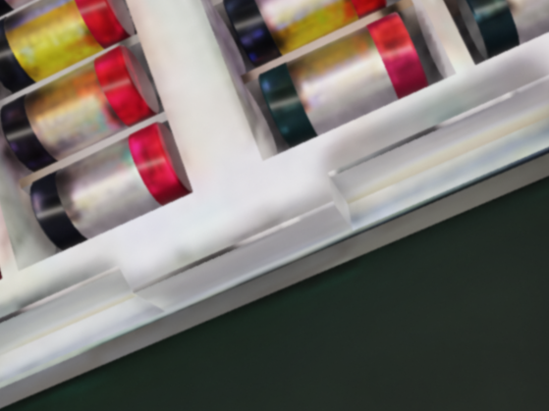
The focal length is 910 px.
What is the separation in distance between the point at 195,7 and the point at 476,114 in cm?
6.8

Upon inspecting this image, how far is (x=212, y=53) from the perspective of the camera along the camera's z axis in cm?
20.2

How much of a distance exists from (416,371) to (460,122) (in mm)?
55

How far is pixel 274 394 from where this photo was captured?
0.671ft

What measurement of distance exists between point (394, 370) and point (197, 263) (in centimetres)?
4.9

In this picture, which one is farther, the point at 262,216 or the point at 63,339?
the point at 63,339

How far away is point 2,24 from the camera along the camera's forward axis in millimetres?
223

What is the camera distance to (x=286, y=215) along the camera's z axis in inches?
7.41

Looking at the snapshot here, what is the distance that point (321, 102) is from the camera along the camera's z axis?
197 mm

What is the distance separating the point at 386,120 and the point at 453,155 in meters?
0.021

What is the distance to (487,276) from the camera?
0.652 ft

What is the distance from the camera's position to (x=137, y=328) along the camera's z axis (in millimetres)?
213

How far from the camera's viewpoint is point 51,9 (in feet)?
0.719

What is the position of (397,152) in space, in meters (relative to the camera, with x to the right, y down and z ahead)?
(0.025, -0.011, 0.189)

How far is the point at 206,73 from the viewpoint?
0.201 m

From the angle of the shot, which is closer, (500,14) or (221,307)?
(500,14)

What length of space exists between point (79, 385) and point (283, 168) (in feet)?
0.248

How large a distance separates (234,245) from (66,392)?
0.204 ft

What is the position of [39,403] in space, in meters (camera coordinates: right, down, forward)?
(-0.057, 0.048, 0.219)

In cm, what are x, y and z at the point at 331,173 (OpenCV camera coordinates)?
(1.2, -0.7, 18.8)
